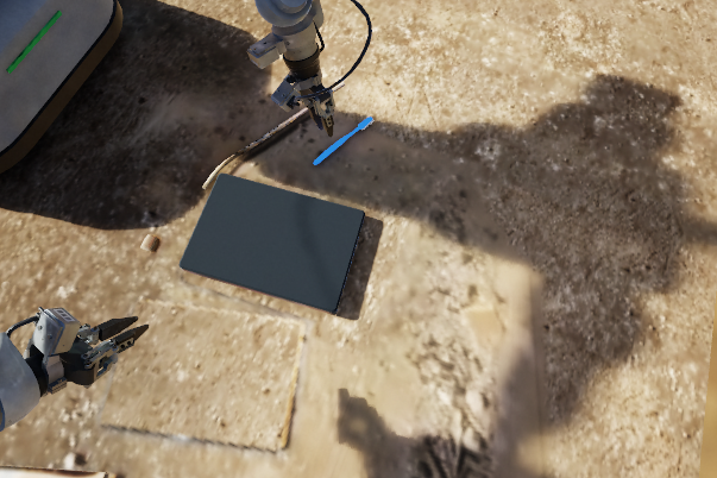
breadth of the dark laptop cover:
211 mm.
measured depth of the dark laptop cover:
1037 mm.
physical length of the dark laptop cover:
311 mm.
